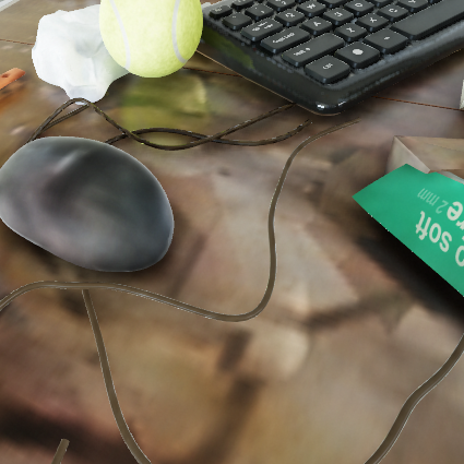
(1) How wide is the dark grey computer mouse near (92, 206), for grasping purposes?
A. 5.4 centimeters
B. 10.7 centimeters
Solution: A
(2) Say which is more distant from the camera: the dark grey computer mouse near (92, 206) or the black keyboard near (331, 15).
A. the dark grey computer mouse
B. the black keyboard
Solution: B
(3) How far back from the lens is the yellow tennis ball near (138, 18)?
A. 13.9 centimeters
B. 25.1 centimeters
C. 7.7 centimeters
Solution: B
